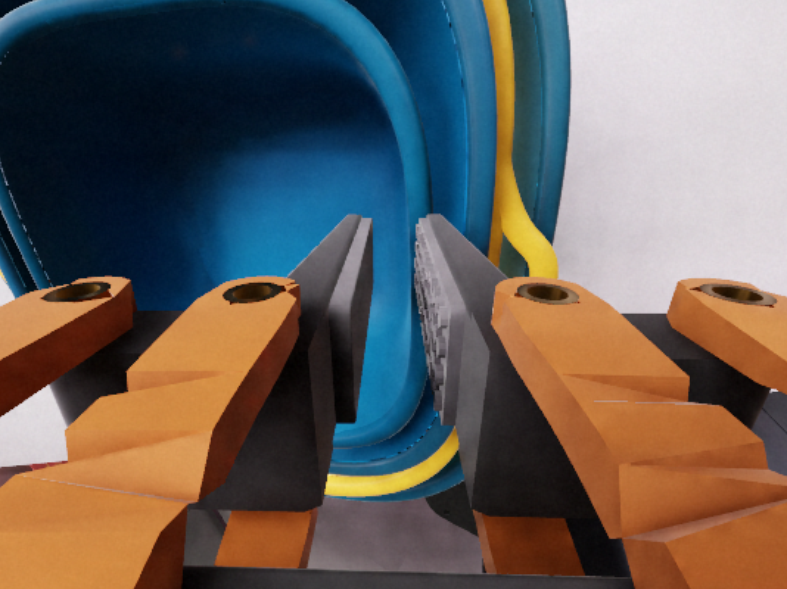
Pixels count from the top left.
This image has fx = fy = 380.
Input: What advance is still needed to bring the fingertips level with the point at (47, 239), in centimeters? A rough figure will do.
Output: approximately 5 cm
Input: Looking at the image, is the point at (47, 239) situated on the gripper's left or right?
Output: left
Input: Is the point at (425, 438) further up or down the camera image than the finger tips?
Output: down
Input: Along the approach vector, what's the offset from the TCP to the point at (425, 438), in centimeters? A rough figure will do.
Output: approximately 1 cm
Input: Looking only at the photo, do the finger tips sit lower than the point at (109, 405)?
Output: no
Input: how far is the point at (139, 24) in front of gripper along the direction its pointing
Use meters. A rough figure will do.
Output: approximately 0.04 m
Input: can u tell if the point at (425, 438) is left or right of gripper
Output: right
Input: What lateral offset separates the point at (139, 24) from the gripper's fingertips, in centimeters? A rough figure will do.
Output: left: 8 cm
